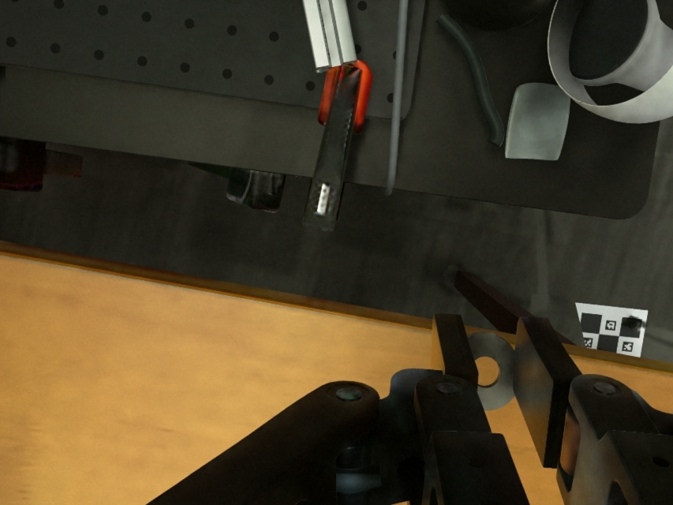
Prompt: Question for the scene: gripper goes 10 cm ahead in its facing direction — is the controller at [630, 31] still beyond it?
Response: yes

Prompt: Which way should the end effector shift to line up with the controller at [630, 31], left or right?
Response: right

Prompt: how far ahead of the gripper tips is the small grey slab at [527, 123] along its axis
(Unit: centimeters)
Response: 28.1

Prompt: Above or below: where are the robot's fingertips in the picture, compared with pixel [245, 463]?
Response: above

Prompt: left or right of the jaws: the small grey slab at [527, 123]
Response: right

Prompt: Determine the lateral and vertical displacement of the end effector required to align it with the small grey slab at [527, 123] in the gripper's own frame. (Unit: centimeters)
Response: 6.7 right; 2.8 up

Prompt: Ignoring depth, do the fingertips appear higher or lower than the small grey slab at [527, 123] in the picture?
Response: lower

